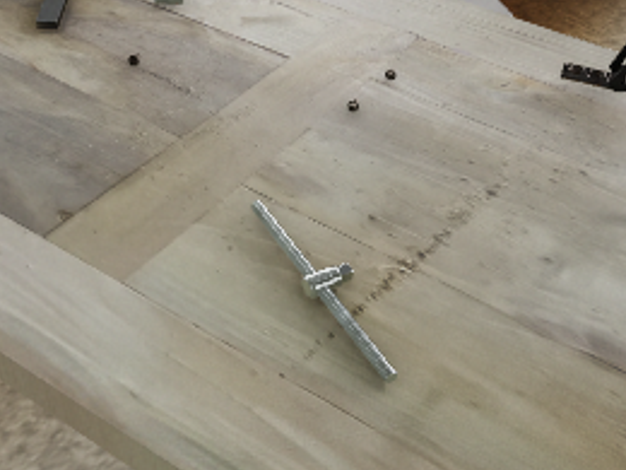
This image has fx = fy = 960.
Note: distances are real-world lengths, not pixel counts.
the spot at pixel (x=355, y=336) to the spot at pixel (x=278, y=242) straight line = 0.138 m
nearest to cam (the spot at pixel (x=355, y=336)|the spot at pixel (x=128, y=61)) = the spot at pixel (x=355, y=336)
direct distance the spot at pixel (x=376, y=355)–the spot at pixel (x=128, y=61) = 0.546 m
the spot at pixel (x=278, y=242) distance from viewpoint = 0.927 m
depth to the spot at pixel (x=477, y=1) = 2.060 m
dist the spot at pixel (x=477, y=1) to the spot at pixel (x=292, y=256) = 1.321 m
